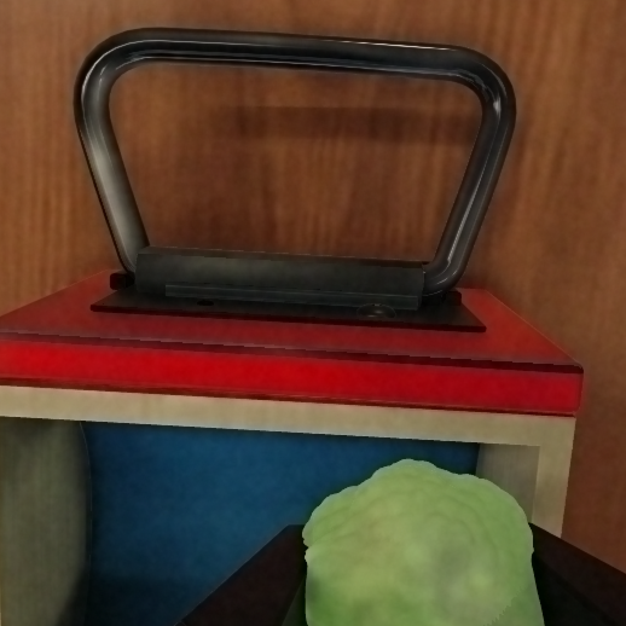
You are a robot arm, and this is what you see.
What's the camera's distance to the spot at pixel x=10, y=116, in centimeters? roughly 20.3 cm
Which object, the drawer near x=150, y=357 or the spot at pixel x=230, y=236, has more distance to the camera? the spot at pixel x=230, y=236
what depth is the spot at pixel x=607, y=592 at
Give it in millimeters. roughly 78 mm
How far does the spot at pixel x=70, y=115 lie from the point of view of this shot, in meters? roughly 0.203 m
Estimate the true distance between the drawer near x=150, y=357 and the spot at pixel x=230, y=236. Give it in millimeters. roughly 86 mm
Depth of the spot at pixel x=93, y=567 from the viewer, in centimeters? roughly 18.2 cm
